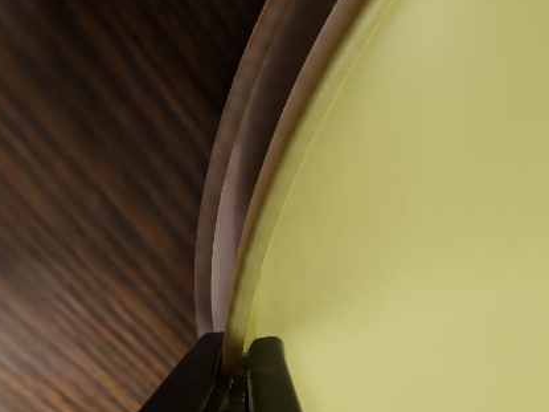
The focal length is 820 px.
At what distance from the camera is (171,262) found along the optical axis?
13.4 centimetres

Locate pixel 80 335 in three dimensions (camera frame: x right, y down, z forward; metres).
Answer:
(-0.033, 0.022, 0.138)

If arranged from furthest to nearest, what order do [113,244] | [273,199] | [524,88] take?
[113,244] > [524,88] > [273,199]

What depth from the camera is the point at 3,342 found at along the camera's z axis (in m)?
0.135

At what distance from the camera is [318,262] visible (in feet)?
0.369

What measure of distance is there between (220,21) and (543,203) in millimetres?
54

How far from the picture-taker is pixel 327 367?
0.410ft

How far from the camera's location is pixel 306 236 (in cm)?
10.9

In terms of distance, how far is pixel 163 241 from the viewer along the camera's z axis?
13.2 cm

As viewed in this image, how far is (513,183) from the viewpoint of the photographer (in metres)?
0.116

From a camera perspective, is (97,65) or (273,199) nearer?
(273,199)

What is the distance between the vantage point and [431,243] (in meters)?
0.117

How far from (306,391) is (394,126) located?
0.046m

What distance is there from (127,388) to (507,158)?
7.9 cm

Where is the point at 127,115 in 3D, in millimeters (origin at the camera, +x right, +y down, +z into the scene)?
(-21, -13, 118)

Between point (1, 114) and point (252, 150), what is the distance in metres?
0.035

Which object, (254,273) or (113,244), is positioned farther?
(113,244)

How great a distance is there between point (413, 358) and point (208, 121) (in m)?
0.050

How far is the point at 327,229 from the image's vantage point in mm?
110

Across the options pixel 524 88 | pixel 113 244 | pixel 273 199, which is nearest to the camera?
pixel 273 199

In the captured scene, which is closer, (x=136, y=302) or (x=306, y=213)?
(x=306, y=213)

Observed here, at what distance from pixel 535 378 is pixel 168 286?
2.64 inches

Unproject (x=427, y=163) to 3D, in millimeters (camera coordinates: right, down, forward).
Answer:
(21, -6, 109)
